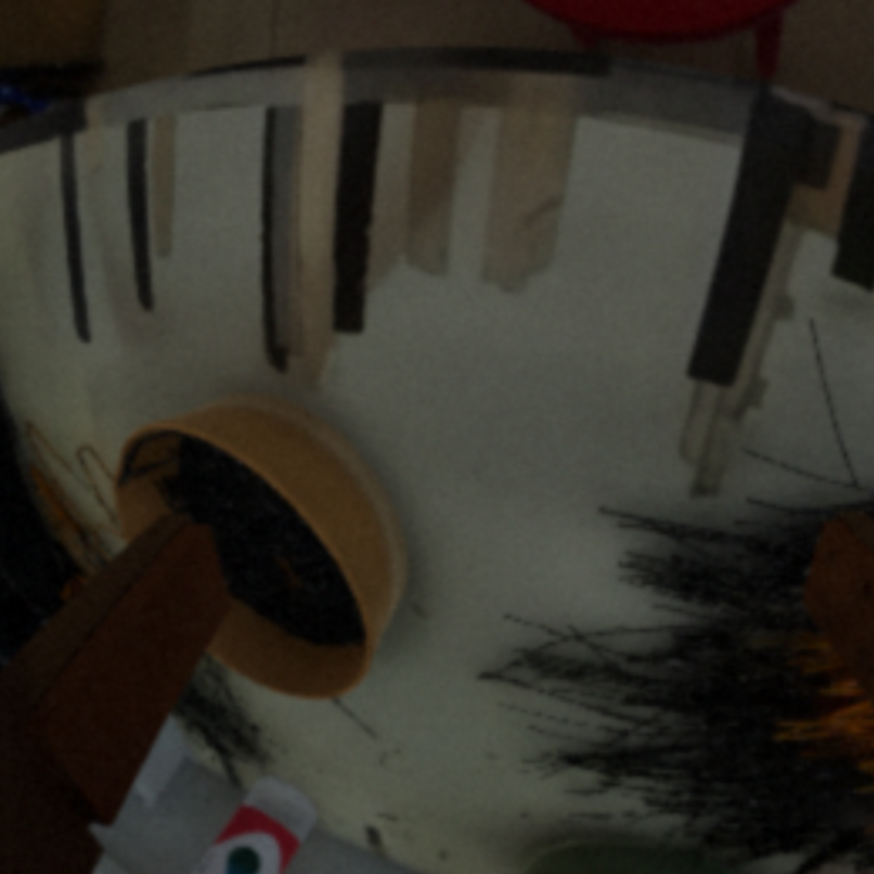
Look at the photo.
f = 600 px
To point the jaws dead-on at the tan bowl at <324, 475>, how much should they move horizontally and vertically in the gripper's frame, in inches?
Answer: left 2.6 and down 1.9
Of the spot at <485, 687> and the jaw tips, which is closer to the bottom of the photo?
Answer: the spot at <485, 687>
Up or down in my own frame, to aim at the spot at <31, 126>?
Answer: up
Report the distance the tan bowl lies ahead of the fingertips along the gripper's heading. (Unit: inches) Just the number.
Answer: 5.4
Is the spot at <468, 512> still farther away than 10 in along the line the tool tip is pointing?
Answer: no
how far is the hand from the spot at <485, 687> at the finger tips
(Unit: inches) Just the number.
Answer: 9.2
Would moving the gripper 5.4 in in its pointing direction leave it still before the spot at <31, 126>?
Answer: yes
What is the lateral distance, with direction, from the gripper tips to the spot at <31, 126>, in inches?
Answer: left 9.9
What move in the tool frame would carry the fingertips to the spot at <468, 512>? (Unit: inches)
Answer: left 0.6, down 2.7 and forward 5.9
